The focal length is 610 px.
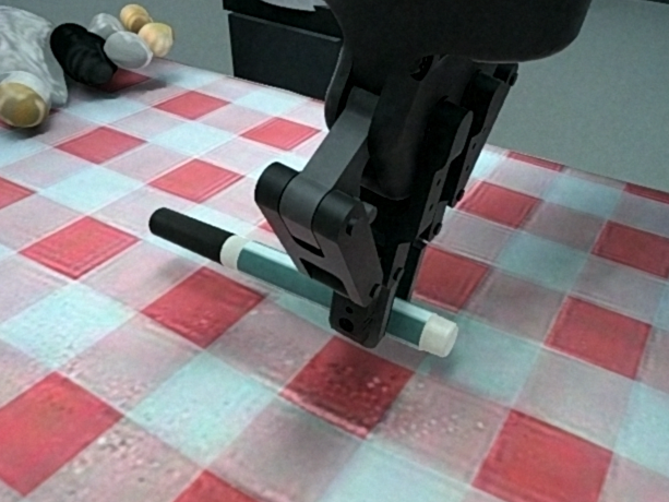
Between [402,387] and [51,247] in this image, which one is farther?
[51,247]

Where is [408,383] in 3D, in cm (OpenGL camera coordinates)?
(3.1, -5.4, -24.8)

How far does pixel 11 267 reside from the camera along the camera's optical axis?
1.021ft

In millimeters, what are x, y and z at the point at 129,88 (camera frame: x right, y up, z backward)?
(-156, 125, -493)

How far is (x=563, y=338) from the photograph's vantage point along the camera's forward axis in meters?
0.27

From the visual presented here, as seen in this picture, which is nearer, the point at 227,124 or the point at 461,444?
the point at 461,444

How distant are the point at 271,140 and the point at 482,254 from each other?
179 mm

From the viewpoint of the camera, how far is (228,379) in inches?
9.91

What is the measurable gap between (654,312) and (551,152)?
1728 millimetres

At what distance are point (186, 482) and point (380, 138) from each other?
13.9 cm

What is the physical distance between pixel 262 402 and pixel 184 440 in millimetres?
31

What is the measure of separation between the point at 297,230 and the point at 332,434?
10.5 cm

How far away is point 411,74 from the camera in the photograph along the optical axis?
14.7 centimetres

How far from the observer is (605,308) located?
0.28 meters

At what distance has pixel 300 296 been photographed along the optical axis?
0.25m

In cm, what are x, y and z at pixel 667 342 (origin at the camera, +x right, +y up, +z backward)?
(15.2, -4.2, -26.5)

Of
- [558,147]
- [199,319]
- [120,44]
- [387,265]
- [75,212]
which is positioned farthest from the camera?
[558,147]

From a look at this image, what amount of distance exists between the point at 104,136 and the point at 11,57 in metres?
0.10

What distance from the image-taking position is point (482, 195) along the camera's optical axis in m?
0.37

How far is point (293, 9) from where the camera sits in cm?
63.4

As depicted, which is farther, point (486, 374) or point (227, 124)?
point (227, 124)

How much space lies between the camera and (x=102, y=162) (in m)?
0.40

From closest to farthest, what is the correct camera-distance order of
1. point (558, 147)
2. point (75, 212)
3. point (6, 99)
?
point (75, 212) < point (6, 99) < point (558, 147)
